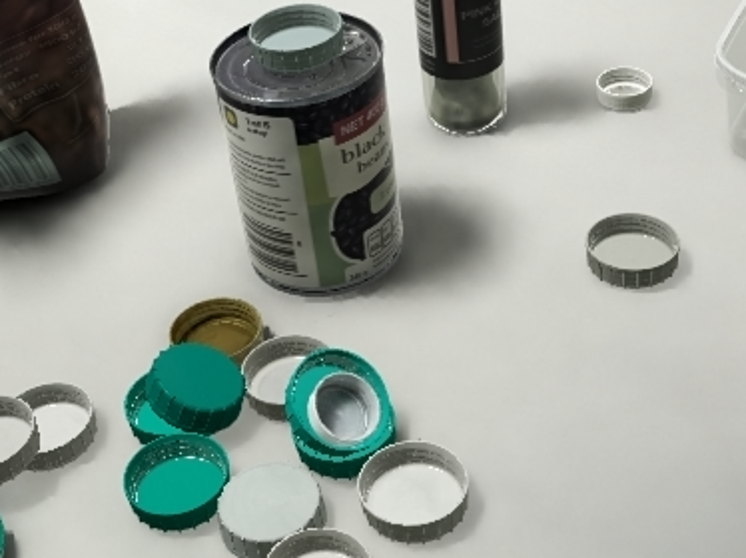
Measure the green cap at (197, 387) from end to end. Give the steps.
Actual span: about 3.8 cm
Opposite edges: (150, 372), (241, 402)
Span in pixels = sqrt((241 - 150)^2 + (402 - 372)^2) = 96 px
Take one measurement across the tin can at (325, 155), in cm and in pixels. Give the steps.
Actual span: about 7.1 cm
Opposite edges: (231, 166), (392, 148)
Span in pixels = sqrt((392 - 231)^2 + (166 - 148)^2) = 162 px
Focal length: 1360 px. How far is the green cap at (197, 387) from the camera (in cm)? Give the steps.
Distance from the camera = focal length * actual span / span in pixels = 1360 * 3.8 / 96 = 53.8 cm
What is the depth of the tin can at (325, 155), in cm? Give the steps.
Distance from the camera = focal length * actual span / span in pixels = 1360 * 7.1 / 162 = 59.6 cm
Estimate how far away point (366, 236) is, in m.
0.601
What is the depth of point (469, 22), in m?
0.665
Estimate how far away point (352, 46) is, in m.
0.590
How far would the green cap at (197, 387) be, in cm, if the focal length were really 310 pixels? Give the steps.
Distance from the camera = focal length * actual span / span in pixels = 310 * 3.8 / 96 = 12.3 cm
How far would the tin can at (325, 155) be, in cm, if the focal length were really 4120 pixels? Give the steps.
Distance from the camera = focal length * actual span / span in pixels = 4120 * 7.1 / 162 = 180.6 cm
